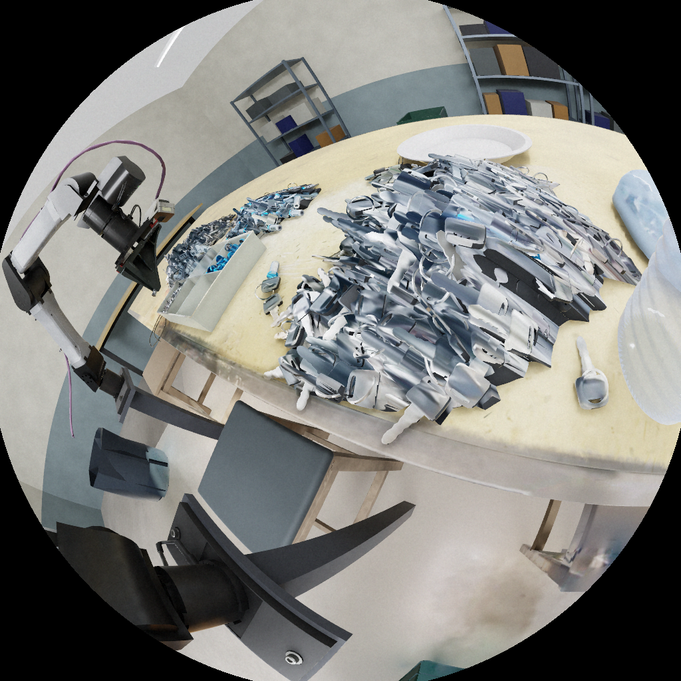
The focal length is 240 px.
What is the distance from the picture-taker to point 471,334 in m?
0.14

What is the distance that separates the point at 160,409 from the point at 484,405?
2.520 feet

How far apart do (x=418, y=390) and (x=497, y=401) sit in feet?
0.18

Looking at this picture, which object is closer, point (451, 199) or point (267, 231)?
point (451, 199)

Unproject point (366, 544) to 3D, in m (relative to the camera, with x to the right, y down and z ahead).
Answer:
(0.047, 0.376, 0.333)

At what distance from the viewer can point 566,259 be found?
117 millimetres

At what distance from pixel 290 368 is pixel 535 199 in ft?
0.81

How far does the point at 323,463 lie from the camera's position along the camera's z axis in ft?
1.48

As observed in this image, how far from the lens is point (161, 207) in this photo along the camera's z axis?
313 mm

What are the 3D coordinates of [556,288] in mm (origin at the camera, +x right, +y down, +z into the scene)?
(147, -35, 115)

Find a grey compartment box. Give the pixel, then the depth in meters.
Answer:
[211, 299], 0.325 meters

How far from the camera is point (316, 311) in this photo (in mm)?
197

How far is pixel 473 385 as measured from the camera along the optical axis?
133 mm

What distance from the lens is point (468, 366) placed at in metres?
0.14

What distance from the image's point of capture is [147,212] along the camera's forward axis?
31.0 centimetres

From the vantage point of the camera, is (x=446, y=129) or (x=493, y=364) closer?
(x=493, y=364)

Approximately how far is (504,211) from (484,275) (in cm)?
7.3

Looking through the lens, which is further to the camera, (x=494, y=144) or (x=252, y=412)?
(x=252, y=412)
